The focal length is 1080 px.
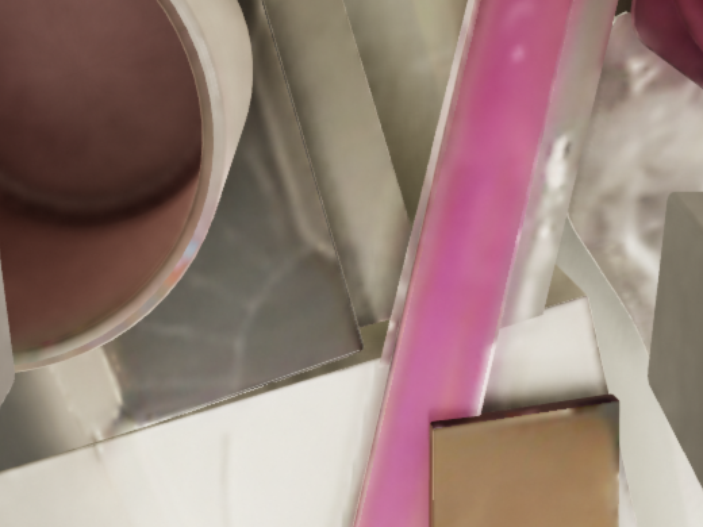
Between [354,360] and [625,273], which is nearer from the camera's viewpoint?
[354,360]

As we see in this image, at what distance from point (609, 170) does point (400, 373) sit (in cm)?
8.0

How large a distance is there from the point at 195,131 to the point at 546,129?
3.37 inches

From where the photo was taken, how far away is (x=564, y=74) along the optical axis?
261mm

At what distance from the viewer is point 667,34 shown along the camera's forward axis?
0.921 feet

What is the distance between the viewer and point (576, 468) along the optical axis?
0.282 meters

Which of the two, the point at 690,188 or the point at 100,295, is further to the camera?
the point at 690,188

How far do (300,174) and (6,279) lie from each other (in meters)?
0.082

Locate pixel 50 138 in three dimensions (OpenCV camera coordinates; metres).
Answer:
(-0.073, -0.030, 0.258)

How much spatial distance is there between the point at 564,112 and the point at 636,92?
0.115 feet

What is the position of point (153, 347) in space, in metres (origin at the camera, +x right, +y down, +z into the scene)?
(-0.051, 0.022, 0.279)

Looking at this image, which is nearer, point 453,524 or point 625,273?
point 453,524

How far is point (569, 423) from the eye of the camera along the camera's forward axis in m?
0.278

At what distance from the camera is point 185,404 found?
28.3cm

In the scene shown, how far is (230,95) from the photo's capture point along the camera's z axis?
0.600 feet

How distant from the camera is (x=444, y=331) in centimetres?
27.2

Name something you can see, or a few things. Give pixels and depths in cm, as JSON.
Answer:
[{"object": "long pink strip", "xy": [453, 249], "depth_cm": 26.6}]

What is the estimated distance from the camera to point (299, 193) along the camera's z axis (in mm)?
271
